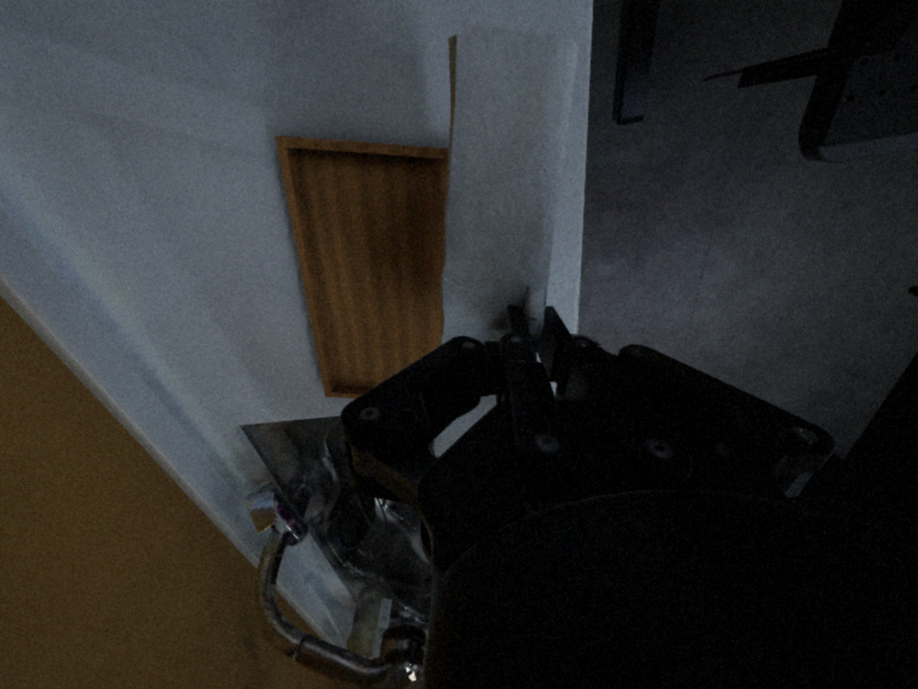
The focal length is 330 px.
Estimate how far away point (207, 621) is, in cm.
55.0
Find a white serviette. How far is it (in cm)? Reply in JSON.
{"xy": [527, 83], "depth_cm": 11.9}
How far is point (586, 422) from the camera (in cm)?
9.1
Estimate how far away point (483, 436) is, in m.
0.09
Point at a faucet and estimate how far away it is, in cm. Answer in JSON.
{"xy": [288, 526], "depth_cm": 55.9}
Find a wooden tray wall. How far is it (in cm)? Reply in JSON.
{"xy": [389, 147], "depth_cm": 29.7}
